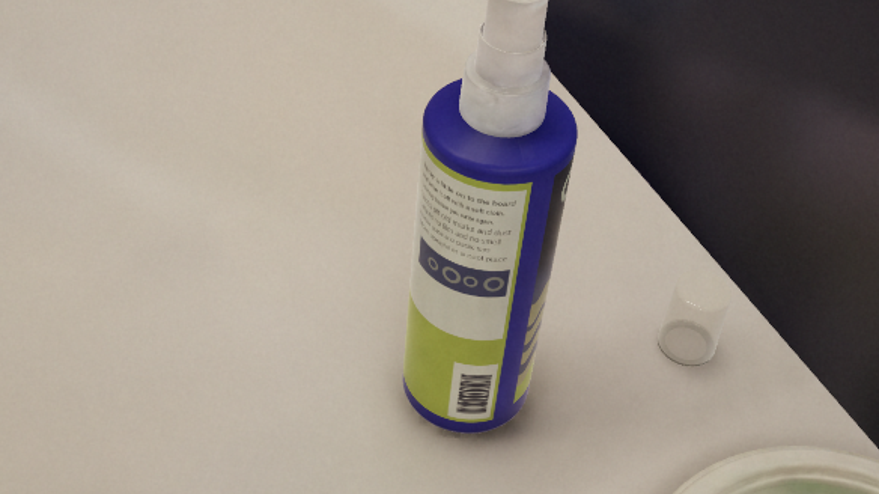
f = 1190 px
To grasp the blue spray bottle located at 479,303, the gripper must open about 4.9cm.
